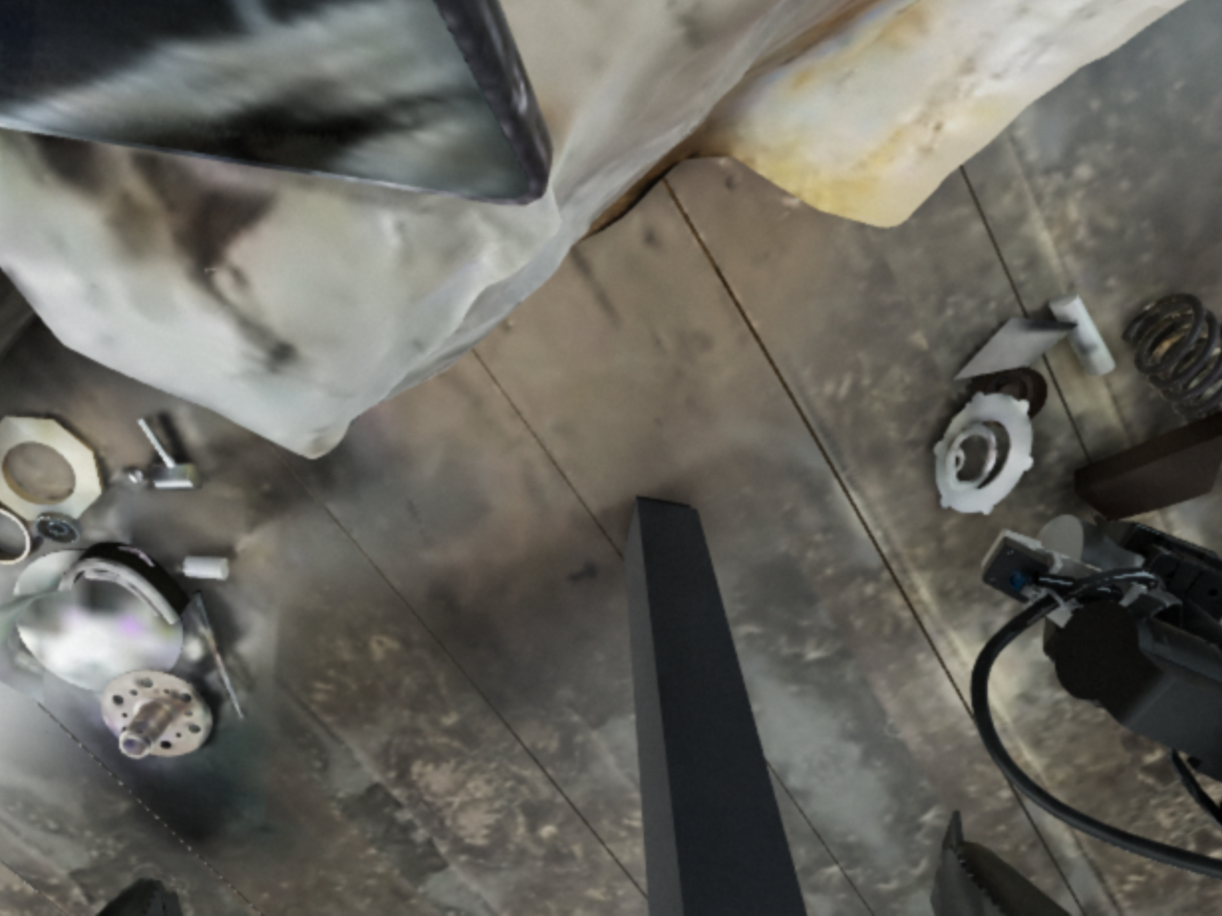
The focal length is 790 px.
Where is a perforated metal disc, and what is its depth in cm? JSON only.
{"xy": [153, 704], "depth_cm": 73.1}
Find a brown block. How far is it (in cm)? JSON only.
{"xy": [1131, 489], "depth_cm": 60.9}
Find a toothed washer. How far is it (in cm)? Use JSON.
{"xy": [974, 497], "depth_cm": 64.8}
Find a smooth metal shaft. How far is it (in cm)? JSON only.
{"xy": [1085, 352], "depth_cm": 59.3}
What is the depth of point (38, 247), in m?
0.164
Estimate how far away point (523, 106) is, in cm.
12.1
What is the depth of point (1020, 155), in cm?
56.1
